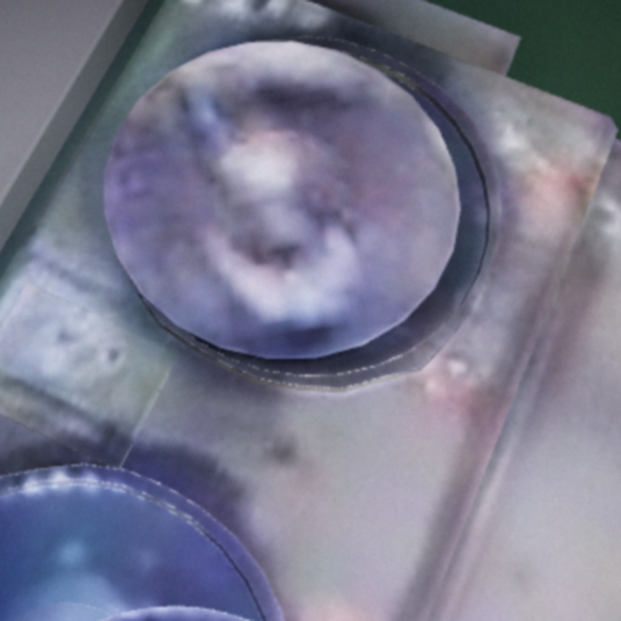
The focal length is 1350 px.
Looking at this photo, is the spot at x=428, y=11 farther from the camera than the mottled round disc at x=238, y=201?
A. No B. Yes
B.
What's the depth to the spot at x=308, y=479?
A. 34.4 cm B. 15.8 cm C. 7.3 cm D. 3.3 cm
B.
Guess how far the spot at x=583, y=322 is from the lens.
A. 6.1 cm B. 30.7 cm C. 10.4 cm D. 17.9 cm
D.
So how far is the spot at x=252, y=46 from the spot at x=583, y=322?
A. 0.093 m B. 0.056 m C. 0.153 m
B.
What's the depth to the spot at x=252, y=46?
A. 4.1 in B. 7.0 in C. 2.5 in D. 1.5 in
B.
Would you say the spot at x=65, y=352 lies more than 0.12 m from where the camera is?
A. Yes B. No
A.
